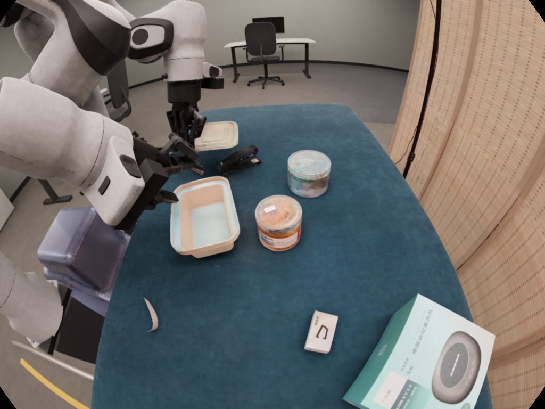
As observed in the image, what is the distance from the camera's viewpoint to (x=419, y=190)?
1197mm

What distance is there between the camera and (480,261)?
68.2 cm

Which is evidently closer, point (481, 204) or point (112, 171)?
point (112, 171)

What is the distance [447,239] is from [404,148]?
0.667m

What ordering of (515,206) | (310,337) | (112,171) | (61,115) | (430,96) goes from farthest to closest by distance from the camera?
(430,96)
(515,206)
(310,337)
(112,171)
(61,115)

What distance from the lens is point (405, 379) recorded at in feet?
0.560

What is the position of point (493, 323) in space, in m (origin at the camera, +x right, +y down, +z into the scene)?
(0.893, 0.480, 0.501)

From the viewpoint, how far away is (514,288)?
0.442 m

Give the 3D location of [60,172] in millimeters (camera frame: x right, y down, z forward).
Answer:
(-206, -31, 149)

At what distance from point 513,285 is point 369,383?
830mm

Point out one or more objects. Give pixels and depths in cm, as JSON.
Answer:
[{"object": "cream container", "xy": [200, 230], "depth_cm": 46.7}, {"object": "black stand", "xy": [436, 45], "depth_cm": 51.9}]

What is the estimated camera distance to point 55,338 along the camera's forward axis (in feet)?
0.855

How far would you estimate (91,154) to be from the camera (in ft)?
0.555

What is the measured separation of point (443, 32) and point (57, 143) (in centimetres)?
139.7

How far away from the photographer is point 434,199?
1.052m

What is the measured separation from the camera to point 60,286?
34.2 centimetres

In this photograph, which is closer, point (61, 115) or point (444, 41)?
point (61, 115)

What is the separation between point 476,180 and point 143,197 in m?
1.166
